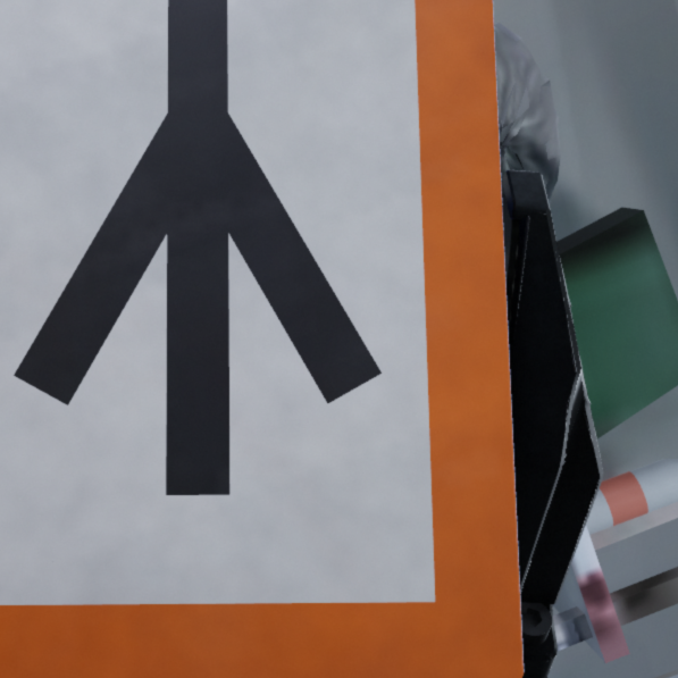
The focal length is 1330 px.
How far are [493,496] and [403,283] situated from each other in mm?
22

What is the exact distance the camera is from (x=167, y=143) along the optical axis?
131 millimetres

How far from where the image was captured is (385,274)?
0.130 m

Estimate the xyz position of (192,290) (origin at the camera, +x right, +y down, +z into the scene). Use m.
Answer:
(-0.014, -0.005, 0.128)

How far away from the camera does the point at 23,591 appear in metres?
0.122

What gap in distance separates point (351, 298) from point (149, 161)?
0.079 ft

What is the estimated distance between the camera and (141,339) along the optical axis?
0.417 feet

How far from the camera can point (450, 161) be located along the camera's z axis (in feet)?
0.435

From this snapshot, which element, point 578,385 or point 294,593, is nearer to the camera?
point 294,593

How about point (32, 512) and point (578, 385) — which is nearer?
point (32, 512)

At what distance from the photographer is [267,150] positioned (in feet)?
0.431

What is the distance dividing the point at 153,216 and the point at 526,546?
2.42 inches

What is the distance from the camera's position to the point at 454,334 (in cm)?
13.0

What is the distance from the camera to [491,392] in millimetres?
129

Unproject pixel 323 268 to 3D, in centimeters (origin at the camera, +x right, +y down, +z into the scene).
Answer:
(-0.2, -0.7, 13.0)

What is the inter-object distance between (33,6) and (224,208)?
0.029 m
